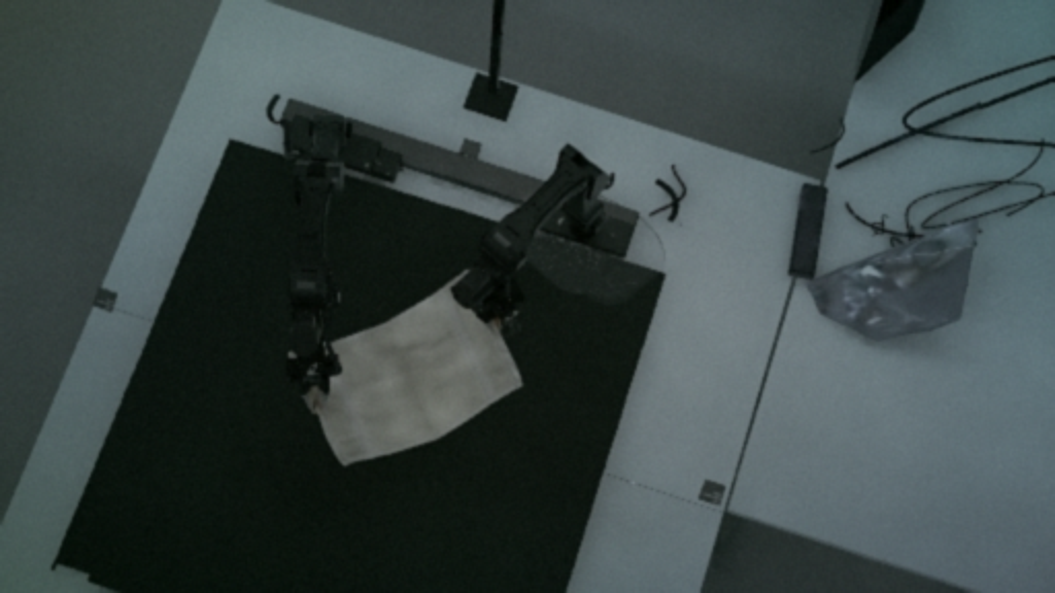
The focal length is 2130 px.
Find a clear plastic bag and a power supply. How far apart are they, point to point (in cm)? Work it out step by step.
Clear plastic bag: at (571, 264), depth ≈ 451.7 cm
Power supply: at (802, 256), depth ≈ 454.3 cm
Difference across the image ≈ 49.2 cm
Depth difference = 454.3 - 451.7 = 2.6 cm
Distance = √(difference across the image² + depth difference²) = √(49.2² + 2.6²) = 49.3 cm
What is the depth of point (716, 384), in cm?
447.8
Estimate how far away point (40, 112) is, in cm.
540.2
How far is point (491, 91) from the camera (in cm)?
466.8
